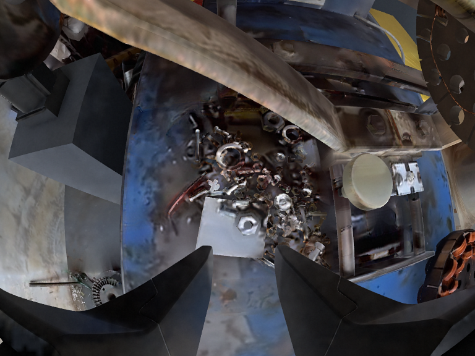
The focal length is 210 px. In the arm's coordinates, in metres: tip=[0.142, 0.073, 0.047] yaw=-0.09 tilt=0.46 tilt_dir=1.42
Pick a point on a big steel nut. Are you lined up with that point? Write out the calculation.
Big steel nut: pixel (268, 116)
Spot straight below the gripper: (238, 248)
Gap right in the picture ≈ 0.026 m
Gap up in the picture ≈ 0.106 m
Picture right, in the arm's axes = (cos(yaw), sin(yaw)) = (cos(-0.09), sin(-0.09)) = (0.996, -0.090)
Picture up, in the arm's axes = (-sin(yaw), cos(yaw)) = (0.090, 0.996)
Move = gap right × picture right + gap up × picture up = 0.026 × (0.996, -0.090) + 0.106 × (0.090, 0.996) = (0.035, 0.103) m
Goal = tip + move = (0.142, 0.073) + (0.035, 0.103) = (0.177, 0.176) m
Distance to move = √(0.035² + 0.103²) = 0.109 m
Lined up (within 0.02 m)? 0.109 ≥ 0.02, so no
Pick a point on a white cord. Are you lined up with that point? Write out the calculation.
White cord: pixel (361, 18)
Spot straight below the gripper: (238, 248)
Gap right in the picture ≈ 0.206 m
Gap up in the picture ≈ 0.331 m
Picture right, in the arm's axes = (cos(yaw), sin(yaw)) = (cos(-0.09), sin(-0.09)) = (0.996, -0.090)
Picture up, in the arm's axes = (-sin(yaw), cos(yaw)) = (0.090, 0.996)
Move = gap right × picture right + gap up × picture up = 0.206 × (0.996, -0.090) + 0.331 × (0.090, 0.996) = (0.235, 0.311) m
Goal = tip + move = (0.142, 0.073) + (0.235, 0.311) = (0.377, 0.384) m
Distance to move = √(0.235² + 0.311²) = 0.390 m
Lined up (within 0.02 m)? 0.390 ≥ 0.02, so no
